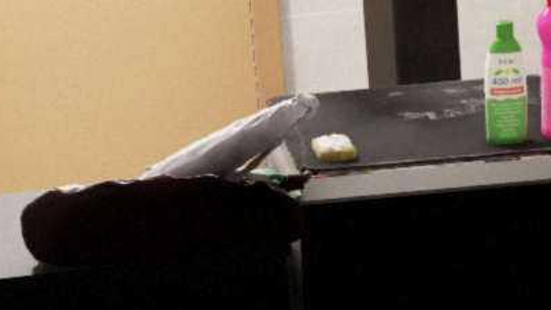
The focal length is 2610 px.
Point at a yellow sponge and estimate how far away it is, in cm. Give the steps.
Pixel: (341, 150)
Edges: (312, 148), (356, 148)
Span in pixels = 356 − 312 = 44 px
Physical span ≈ 7.9 cm
Distance = focal length × physical span / span in pixels = 2610 × 7.9 / 44 = 468.6 cm
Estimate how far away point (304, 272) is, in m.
4.582
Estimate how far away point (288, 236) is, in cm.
444.3
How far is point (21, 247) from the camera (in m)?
4.572
